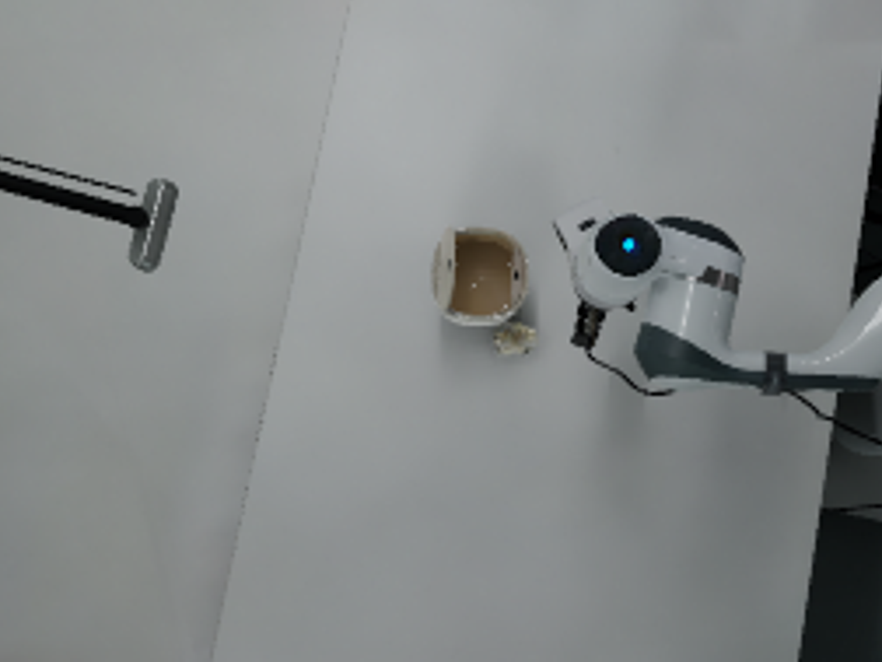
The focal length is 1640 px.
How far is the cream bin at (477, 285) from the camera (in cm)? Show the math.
Actual span ≈ 13.6 cm
Edges: (430, 274), (527, 274)
Apparent span = 527 − 430 = 97 px
Depth = focal length × actual span / apparent span = 1640 × 13.6 / 97 = 229.9 cm
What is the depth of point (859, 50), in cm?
243.8
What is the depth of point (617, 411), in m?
2.353
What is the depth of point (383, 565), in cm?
233.0
